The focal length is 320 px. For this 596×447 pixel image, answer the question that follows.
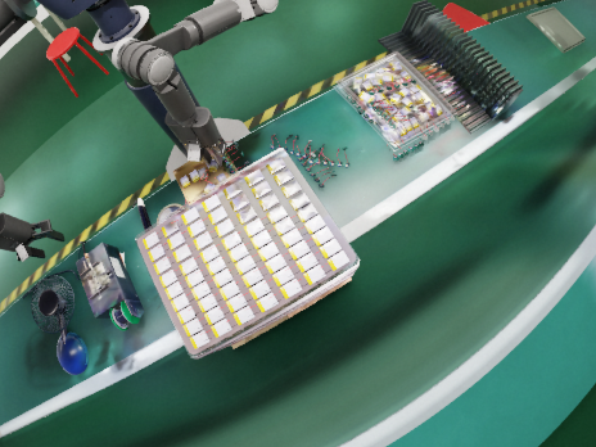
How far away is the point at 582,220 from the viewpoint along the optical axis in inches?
27.70

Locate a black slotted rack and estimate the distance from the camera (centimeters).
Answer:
(446,57), 80.6 centimeters

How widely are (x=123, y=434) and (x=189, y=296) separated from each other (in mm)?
580

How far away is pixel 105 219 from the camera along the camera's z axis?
1.61 m

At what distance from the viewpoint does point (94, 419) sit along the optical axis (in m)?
0.66

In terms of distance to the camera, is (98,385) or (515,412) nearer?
(515,412)

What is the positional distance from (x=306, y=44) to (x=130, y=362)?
1.95m

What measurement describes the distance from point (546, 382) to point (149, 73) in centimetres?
110.8

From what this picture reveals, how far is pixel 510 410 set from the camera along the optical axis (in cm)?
59.0

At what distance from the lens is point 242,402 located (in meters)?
0.66

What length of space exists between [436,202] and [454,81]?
1.332 feet

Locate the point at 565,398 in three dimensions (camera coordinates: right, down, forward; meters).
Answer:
(0.751, 0.494, 0.572)

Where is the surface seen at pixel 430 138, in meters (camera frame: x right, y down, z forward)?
(0.359, -0.231, 0.789)

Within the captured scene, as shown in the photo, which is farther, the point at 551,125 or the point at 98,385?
the point at 551,125

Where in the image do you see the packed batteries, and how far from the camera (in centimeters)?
(321, 234), 48.1 centimeters

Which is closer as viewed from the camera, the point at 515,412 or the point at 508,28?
the point at 515,412

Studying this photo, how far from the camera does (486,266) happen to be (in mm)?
701

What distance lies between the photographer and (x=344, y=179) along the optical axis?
77.5 cm

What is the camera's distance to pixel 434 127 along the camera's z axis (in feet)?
2.51
